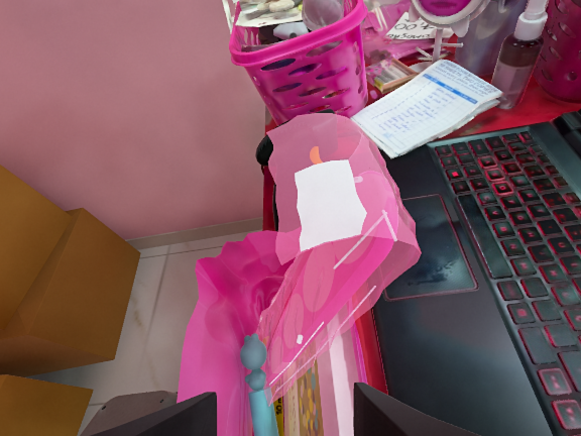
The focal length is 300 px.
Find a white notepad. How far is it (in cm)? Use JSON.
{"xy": [421, 113], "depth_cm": 37.9}
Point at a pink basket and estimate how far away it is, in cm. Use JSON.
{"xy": [355, 13], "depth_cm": 30.9}
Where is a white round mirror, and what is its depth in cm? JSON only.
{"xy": [451, 10], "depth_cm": 35.0}
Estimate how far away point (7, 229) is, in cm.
105.8
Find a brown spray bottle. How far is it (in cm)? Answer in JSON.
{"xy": [520, 65], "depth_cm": 34.7}
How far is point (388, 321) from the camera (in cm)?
24.6
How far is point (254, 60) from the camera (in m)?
0.326
